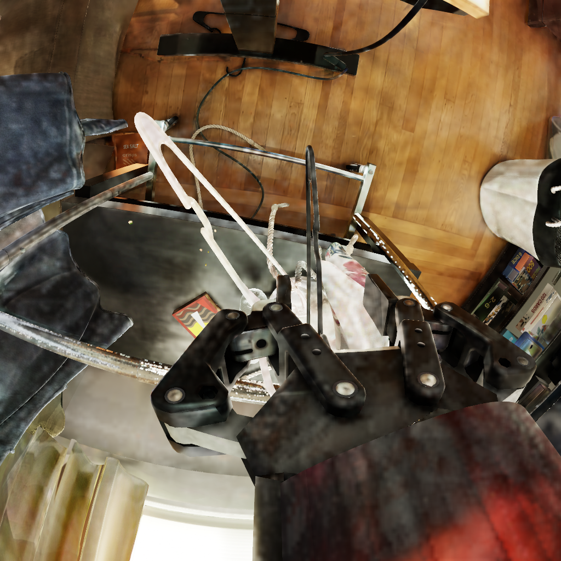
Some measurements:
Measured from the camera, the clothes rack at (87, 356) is 19.7 cm away.
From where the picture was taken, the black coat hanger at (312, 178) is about 30.5 cm away.
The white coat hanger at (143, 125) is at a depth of 20.5 cm.
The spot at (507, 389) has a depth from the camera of 7.6 cm.
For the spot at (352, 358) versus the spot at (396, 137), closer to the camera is the spot at (352, 358).
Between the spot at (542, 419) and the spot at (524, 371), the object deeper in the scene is the spot at (542, 419).
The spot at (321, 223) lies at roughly 105.0 cm from the camera.
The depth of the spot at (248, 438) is 6.5 cm.
